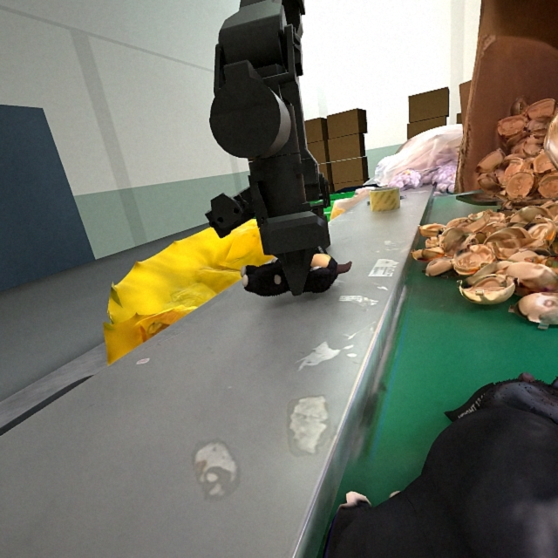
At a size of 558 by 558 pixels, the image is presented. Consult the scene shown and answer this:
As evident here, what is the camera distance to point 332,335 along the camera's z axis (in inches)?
12.00

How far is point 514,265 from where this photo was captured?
359mm

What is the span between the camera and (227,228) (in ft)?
1.140

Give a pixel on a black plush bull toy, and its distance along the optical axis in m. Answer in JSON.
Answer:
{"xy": [272, 285], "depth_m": 0.380}

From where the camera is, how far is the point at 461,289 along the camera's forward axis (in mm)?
372

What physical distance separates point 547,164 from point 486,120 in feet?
0.619

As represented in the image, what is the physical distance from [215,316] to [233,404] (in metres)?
0.168

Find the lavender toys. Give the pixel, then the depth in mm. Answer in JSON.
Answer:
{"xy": [415, 182], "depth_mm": 1271}

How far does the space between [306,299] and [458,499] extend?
28.6 centimetres

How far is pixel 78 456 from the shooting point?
0.209 m

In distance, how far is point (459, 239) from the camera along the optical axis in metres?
0.485

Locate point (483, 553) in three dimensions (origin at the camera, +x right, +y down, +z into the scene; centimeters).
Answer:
(6.5, 8.7, 10.3)

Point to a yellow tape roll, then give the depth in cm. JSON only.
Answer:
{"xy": [391, 193], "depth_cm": 89.9}

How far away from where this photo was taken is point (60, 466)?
8.03 inches

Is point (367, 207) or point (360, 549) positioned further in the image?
point (367, 207)

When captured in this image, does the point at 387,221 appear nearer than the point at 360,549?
No

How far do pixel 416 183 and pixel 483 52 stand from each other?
0.618 meters

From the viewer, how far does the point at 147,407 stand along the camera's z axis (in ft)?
0.806

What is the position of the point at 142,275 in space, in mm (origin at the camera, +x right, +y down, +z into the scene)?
(-456, -13, 1081)

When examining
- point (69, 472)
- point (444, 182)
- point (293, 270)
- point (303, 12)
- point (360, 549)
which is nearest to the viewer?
point (360, 549)
